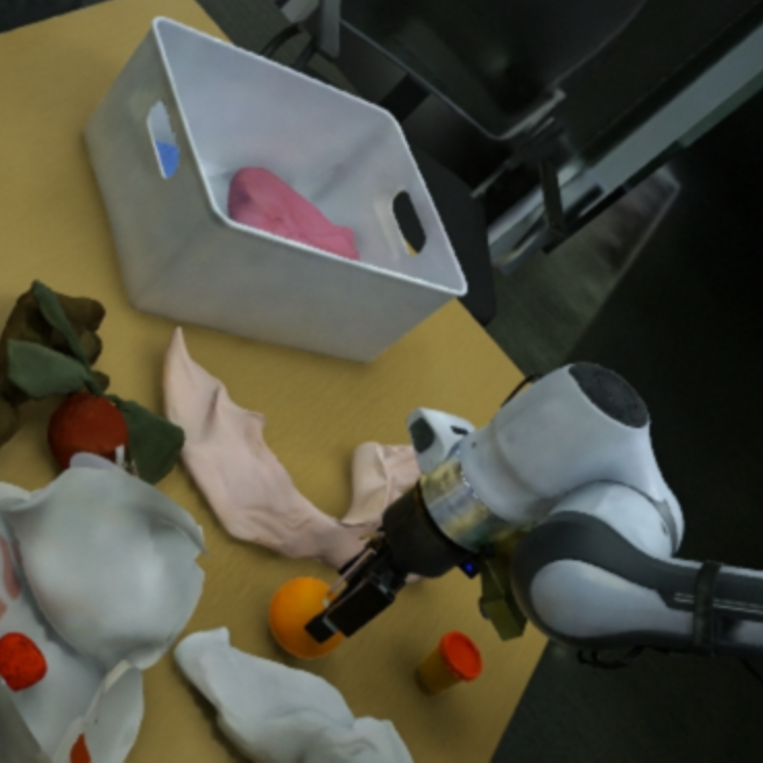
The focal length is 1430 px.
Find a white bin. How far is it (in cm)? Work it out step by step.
Pixel: (362, 158)
Edge pixels: (84, 136), (465, 293)
Apparent span = √((465 - 84)² + (293 - 136)²) = 412 px
Physical span ≈ 45.7 cm
Distance from the camera = focal length × physical span / apparent span = 1430 × 45.7 / 412 = 158.6 cm
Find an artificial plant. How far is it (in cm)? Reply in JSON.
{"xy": [104, 422], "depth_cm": 122.0}
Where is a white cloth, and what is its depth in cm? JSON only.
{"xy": [251, 706], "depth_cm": 119.1}
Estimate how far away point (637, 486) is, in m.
1.093
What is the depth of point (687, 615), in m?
0.999
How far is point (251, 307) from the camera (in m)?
1.494
